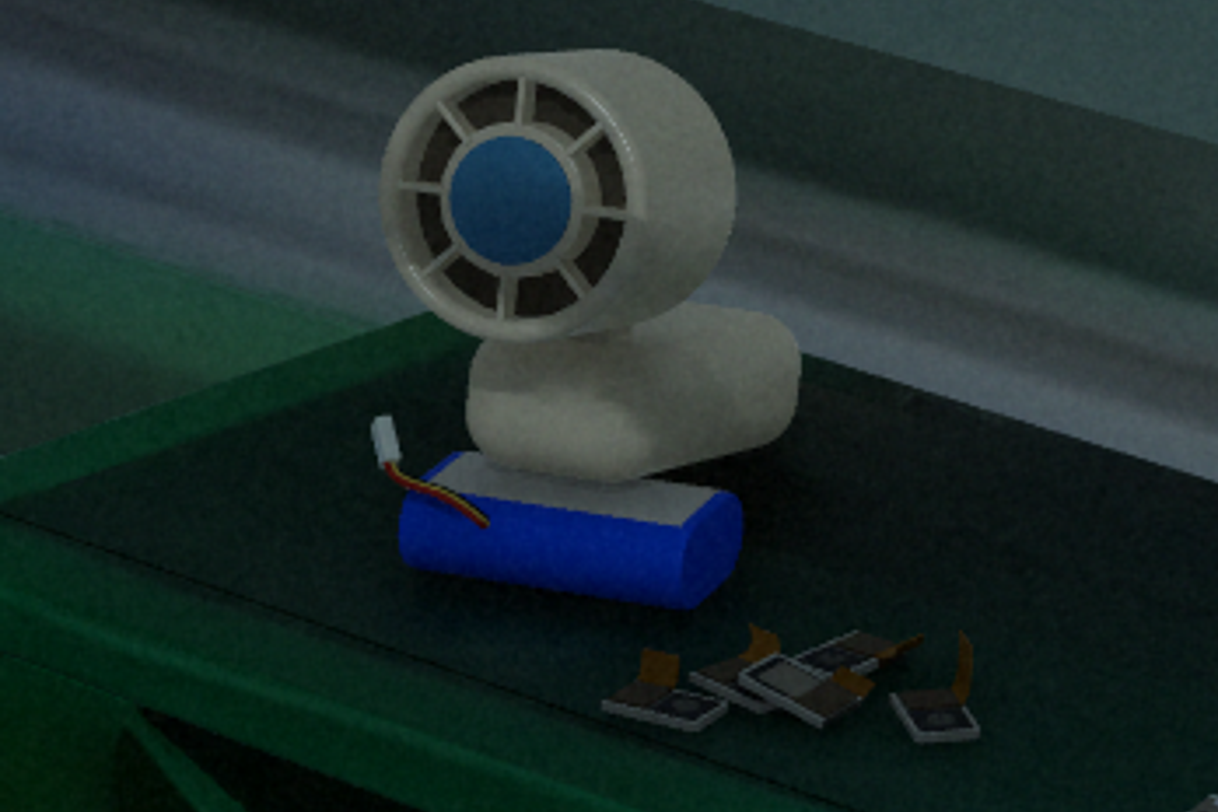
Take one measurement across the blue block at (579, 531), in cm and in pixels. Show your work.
True size ~ 7.3 cm
Edges: (406, 493), (734, 565)
Apparent size = sqrt((734 - 406)**2 + (565 - 493)**2) = 336 px
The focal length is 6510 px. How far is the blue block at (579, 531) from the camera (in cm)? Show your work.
Depth = focal length * true size / apparent size = 6510 * 7.3 / 336 = 141.4 cm
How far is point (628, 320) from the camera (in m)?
1.411
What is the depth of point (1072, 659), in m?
1.408
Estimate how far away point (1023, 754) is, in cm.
135.8
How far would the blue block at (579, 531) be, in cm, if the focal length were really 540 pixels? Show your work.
Depth = focal length * true size / apparent size = 540 * 7.3 / 336 = 11.7 cm
